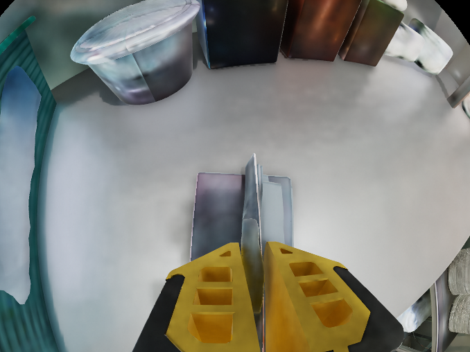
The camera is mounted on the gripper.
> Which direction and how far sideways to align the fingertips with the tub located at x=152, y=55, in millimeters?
76 millimeters left
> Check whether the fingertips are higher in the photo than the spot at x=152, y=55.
no
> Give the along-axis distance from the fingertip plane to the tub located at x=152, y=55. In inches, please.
4.7 inches
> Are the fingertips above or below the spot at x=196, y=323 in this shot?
above
